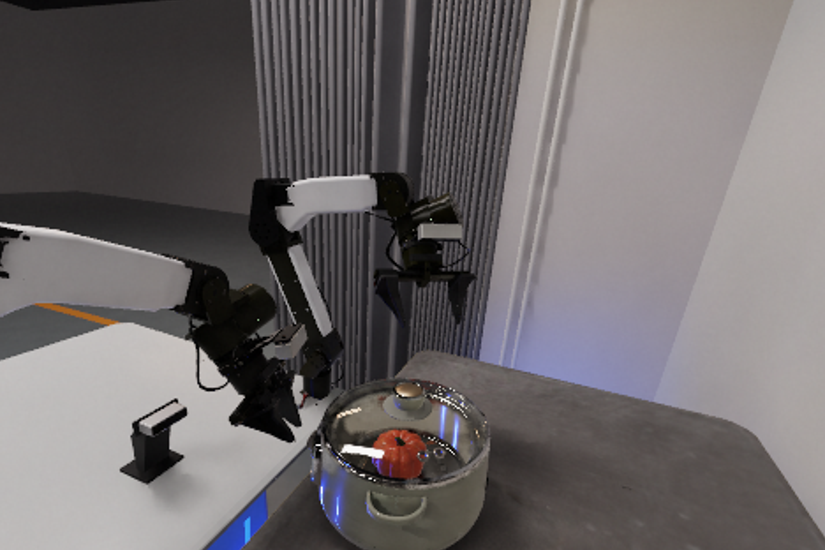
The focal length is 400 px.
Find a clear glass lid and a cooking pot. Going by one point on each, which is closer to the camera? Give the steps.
Clear glass lid: at (425, 441), depth ≈ 50.2 cm
Cooking pot: at (372, 513), depth ≈ 43.9 cm
Compare the depths: 43.9 < 50.2
Answer: cooking pot
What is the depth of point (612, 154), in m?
1.36
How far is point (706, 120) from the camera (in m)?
1.25
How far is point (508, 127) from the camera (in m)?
1.44
